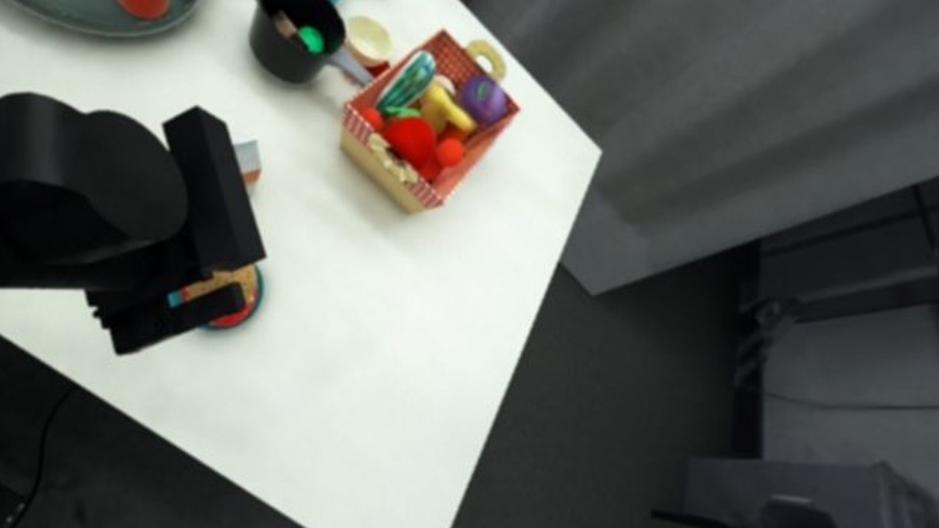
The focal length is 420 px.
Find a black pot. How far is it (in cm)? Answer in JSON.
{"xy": [325, 20], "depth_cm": 59.8}
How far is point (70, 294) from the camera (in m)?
0.41
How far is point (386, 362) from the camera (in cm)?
55.1
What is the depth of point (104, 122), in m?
0.17
